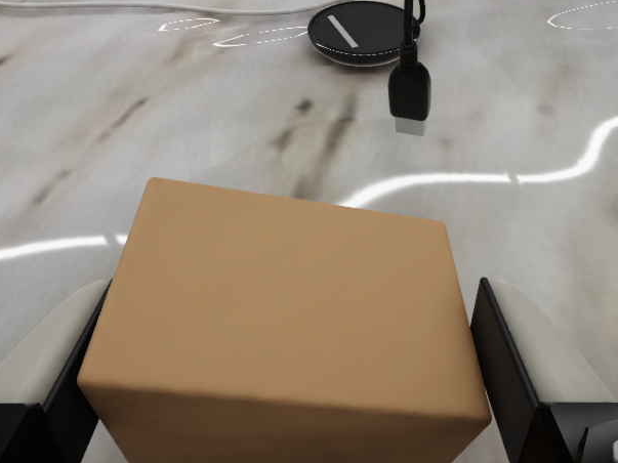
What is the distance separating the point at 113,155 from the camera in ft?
0.792

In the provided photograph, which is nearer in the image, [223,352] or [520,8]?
[223,352]

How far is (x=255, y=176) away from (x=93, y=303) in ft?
0.446

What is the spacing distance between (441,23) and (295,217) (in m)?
0.240

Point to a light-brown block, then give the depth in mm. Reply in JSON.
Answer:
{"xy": [214, 342], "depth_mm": 92}

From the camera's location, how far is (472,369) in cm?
9.8

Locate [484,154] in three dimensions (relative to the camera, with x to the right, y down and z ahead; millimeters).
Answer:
(77, -34, 232)

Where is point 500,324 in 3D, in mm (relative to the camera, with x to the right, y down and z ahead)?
(34, 16, 92)

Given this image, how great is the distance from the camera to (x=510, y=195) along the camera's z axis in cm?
21.4

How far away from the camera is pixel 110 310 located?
0.304 feet

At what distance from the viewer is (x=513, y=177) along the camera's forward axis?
0.222 metres

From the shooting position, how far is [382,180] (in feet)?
0.733

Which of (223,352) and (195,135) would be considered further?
(195,135)

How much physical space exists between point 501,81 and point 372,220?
18.5cm

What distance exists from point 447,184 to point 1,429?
7.29 inches

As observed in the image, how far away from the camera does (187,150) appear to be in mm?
243

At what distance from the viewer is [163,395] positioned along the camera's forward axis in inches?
3.36
